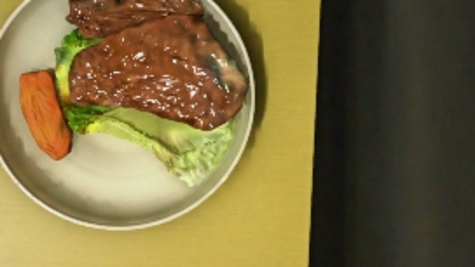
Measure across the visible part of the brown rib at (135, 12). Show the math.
True size ≈ 10.5 cm
Opposite edges: (70, 12), (203, 12)
Apparent size = 203 − 70 = 133 px
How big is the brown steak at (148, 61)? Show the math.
True size ≈ 13.3 cm
Opposite edges: (83, 48), (249, 82)
Apparent size = √((249 − 83)² + (82 − 48)²) = 169 px
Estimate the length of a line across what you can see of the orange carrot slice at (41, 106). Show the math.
True size ≈ 7.4 cm
Opposite edges: (29, 71), (60, 160)
Apparent size = √((60 − 29)² + (160 − 71)²) = 94 px
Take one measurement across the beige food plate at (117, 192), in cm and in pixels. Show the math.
True size ≈ 21.1 cm
Opposite edges: (23, 191), (213, 1)
Apparent size = √((213 − 23)² + (191 − 1)²) = 269 px
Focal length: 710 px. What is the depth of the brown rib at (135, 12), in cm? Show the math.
Depth = focal length × true size / apparent size = 710 × 10.5 / 133 = 56.1 cm
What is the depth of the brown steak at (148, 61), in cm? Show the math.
Depth = focal length × true size / apparent size = 710 × 13.3 / 169 = 55.9 cm
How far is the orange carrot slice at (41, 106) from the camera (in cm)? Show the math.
Depth = focal length × true size / apparent size = 710 × 7.4 / 94 = 55.9 cm
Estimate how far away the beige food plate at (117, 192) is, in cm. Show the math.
Depth = focal length × true size / apparent size = 710 × 21.1 / 269 = 55.7 cm
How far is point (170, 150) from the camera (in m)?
0.577
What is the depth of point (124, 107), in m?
0.558
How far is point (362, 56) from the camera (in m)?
0.740
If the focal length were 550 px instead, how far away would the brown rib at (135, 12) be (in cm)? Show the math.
Depth = focal length × true size / apparent size = 550 × 10.5 / 133 = 43.4 cm
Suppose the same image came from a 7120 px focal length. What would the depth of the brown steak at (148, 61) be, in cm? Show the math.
Depth = focal length × true size / apparent size = 7120 × 13.3 / 169 = 560.3 cm
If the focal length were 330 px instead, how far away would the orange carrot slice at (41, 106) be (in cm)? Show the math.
Depth = focal length × true size / apparent size = 330 × 7.4 / 94 = 26.0 cm
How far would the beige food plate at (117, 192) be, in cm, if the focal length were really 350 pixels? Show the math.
Depth = focal length × true size / apparent size = 350 × 21.1 / 269 = 27.5 cm
